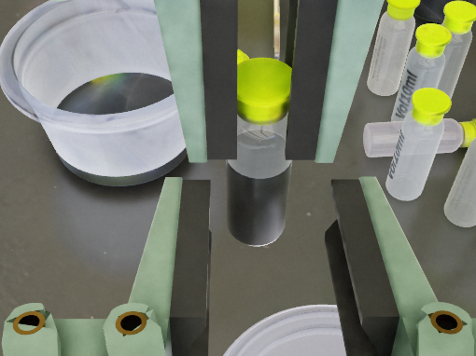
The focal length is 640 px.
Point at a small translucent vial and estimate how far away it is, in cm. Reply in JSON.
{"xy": [398, 47], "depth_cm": 33.5}
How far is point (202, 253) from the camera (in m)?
0.148
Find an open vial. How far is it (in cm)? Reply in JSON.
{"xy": [460, 211], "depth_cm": 29.7}
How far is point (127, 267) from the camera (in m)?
0.293
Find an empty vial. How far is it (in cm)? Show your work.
Pixel: (414, 153)
Edge pixels: (394, 149), (432, 160)
Span in pixels = sqrt((432 - 394)**2 + (160 - 149)**2) = 40 px
Real span ~ 1.7 cm
Depth = focal length * real span / span in pixels = 640 * 1.7 / 40 = 27.2 cm
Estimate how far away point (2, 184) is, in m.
0.325
